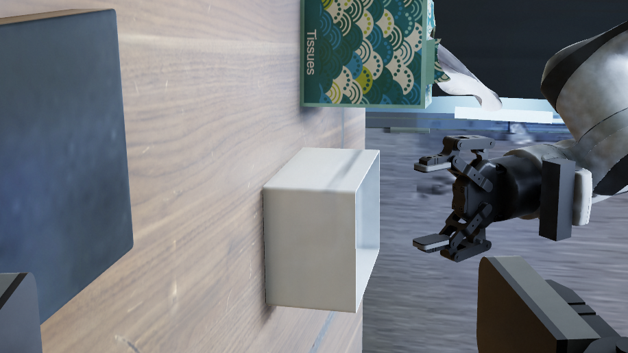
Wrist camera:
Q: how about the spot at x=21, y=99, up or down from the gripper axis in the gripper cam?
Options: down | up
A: up
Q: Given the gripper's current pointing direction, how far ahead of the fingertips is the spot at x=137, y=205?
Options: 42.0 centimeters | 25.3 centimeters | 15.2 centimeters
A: 25.3 centimeters
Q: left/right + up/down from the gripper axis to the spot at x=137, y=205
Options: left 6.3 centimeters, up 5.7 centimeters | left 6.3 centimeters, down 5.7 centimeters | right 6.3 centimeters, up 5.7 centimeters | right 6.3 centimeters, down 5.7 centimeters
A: left 6.3 centimeters, down 5.7 centimeters
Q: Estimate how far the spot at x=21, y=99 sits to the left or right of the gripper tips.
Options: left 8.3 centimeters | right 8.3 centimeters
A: left 8.3 centimeters
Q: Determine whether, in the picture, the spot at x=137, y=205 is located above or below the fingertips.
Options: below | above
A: above
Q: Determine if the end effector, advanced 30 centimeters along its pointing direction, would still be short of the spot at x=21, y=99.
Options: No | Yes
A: No
